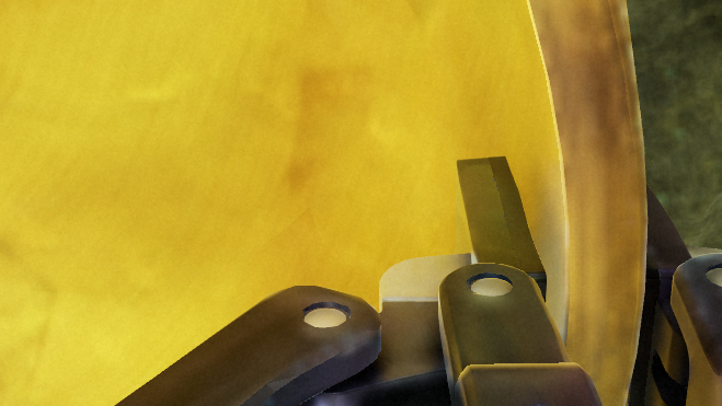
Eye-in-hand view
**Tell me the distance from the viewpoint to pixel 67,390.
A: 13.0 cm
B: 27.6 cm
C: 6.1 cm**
B

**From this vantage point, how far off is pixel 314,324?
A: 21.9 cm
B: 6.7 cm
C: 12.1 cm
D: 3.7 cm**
C

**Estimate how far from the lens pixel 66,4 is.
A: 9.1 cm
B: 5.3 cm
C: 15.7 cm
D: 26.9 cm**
D

